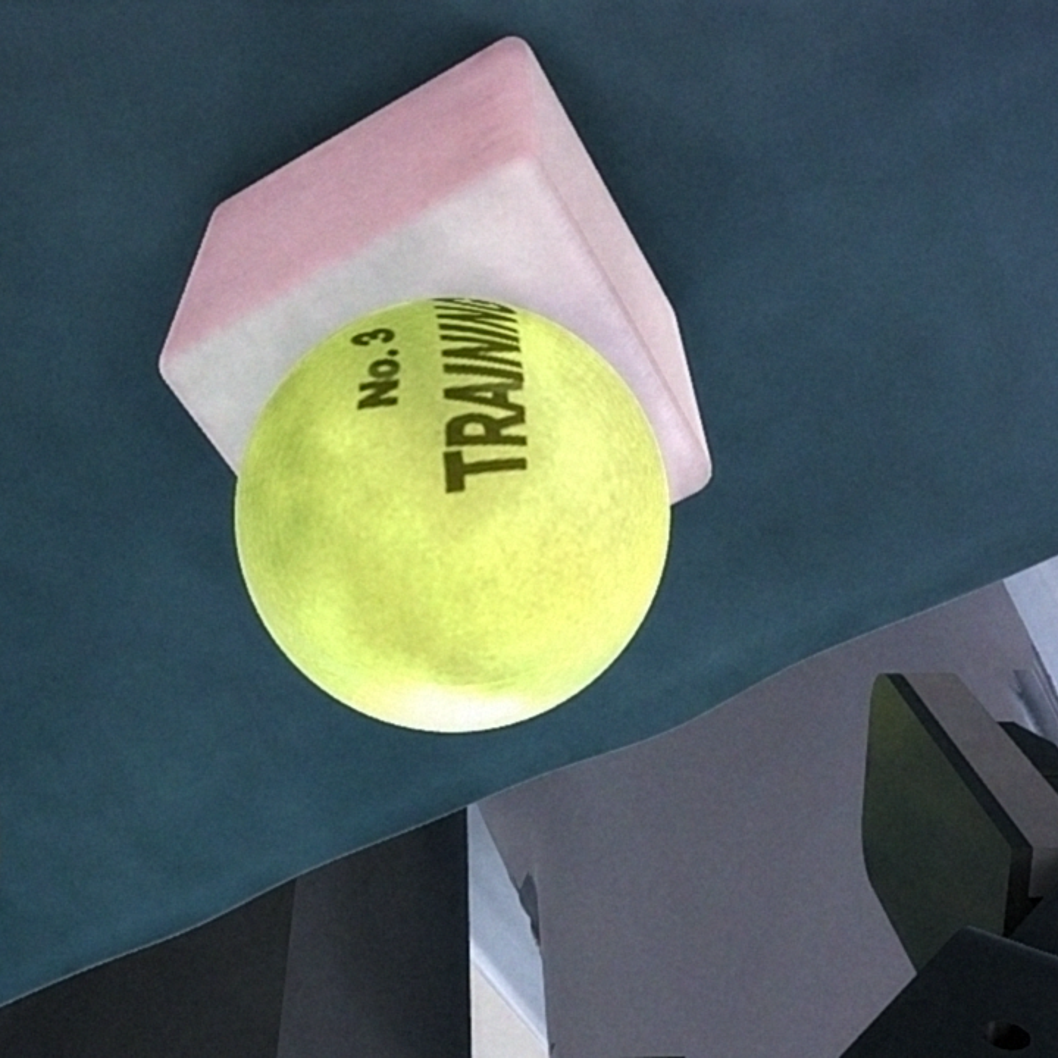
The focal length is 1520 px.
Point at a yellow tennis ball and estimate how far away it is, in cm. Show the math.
Position in the image: (494, 434)
Edges: (298, 360), (605, 667)
Apparent size = √((605 − 298)² + (667 − 360)²) = 434 px
Real size ≈ 6.3 cm
Distance from the camera = focal length × real size / apparent size = 1520 × 6.3 / 434 = 22.1 cm
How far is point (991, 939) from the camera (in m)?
0.089
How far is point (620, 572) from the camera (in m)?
0.215
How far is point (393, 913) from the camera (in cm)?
64.2
